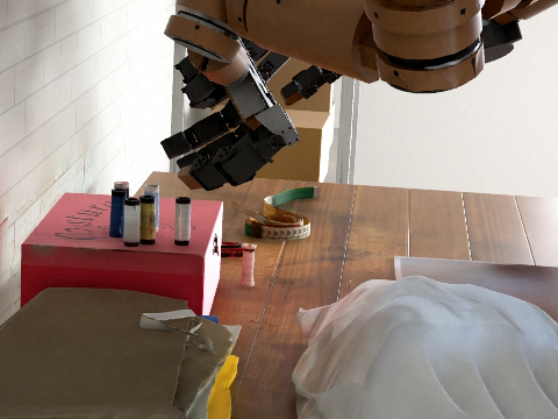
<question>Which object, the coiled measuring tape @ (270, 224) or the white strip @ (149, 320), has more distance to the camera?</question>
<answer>The coiled measuring tape is farther.</answer>
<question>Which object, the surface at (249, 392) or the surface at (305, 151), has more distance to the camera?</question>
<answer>The surface at (305, 151) is farther.</answer>
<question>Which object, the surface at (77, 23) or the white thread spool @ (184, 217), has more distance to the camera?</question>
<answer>The surface at (77, 23) is farther.</answer>
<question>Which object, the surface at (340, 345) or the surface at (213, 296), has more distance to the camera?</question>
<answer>The surface at (213, 296) is farther.</answer>
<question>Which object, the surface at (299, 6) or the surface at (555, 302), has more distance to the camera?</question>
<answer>The surface at (555, 302) is farther.</answer>
